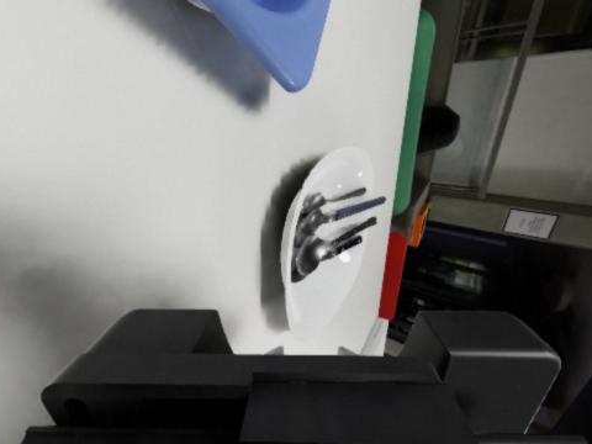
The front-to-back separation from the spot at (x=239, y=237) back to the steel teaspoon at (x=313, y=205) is 7.6 cm.
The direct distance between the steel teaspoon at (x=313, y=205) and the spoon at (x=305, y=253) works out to 5.5 cm.
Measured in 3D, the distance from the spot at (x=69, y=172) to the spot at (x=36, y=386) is 9.7 cm.
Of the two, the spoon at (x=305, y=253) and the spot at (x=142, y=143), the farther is the spoon at (x=305, y=253).
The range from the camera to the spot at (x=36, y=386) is 11.4 cm.
